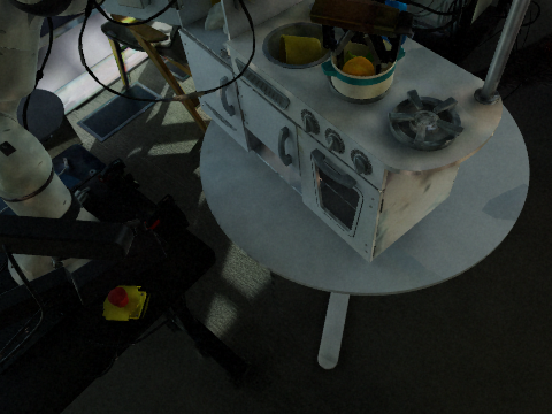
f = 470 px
### Does the gap between the lens and the emergency stop button at (120, 307) exceed 70in?
no

### Does the gap between the lens and the toy fruit at (362, 68) exceed 42in?
no

### Does the gap between the lens and the point at (237, 139) exceed 90in?
no

### Does the gap between the lens and the point at (368, 101) exceed 56in?
no

### Does the gap between the lens and the point at (116, 7) exceed 25in?
yes

### Does the gap between the lens and the point at (122, 13) exceed 100in?
no

### At what distance from the camera does the point at (24, 173) appear? (in inches)
31.3in

